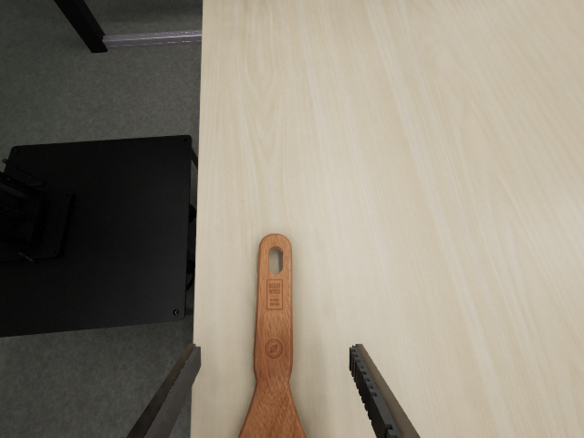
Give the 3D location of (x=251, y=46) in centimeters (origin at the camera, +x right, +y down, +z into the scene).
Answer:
(-4.5, -18.6, 26.7)

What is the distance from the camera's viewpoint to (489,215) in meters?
0.214

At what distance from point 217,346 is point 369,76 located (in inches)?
11.10

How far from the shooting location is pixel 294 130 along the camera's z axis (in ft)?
0.763

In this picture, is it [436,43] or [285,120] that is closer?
[285,120]

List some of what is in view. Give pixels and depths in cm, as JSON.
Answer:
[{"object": "brown wooden spatula", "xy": [285, 421], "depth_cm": 15.1}]

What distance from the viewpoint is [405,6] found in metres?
0.301

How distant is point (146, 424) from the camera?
0.275ft

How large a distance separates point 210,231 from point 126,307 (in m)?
0.501

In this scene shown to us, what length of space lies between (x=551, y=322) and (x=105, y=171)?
0.857 m

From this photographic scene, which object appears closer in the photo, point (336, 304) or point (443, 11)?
point (336, 304)

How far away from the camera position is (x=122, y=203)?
24.52 inches

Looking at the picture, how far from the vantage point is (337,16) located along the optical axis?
28.9cm

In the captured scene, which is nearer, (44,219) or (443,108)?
(443,108)

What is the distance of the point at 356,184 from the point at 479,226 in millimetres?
103

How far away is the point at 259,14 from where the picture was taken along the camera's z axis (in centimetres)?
28.5

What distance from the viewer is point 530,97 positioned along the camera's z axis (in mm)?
262

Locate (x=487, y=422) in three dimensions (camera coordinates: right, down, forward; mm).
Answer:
(122, 128, 165)
